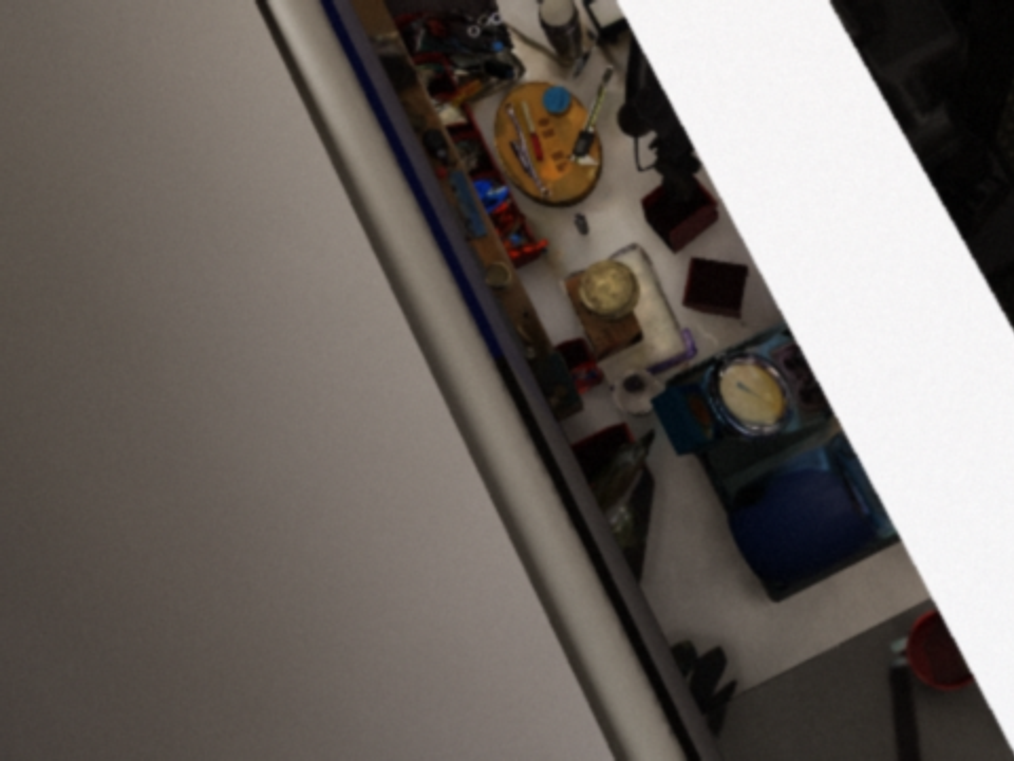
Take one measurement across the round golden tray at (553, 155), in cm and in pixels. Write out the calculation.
Real size ≈ 29.6 cm
Edges: (519, 86), (577, 202)
Size in pixels = √((577 − 519)² + (202 − 86)²) = 130 px
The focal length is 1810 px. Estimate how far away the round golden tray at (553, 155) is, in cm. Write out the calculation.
Depth = focal length × real size / size in pixels = 1810 × 29.6 / 130 = 412.1 cm
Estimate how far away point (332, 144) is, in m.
2.037
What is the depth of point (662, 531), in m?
3.820
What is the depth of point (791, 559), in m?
3.469
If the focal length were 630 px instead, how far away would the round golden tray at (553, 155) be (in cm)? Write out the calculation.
Depth = focal length × real size / size in pixels = 630 × 29.6 / 130 = 143.4 cm
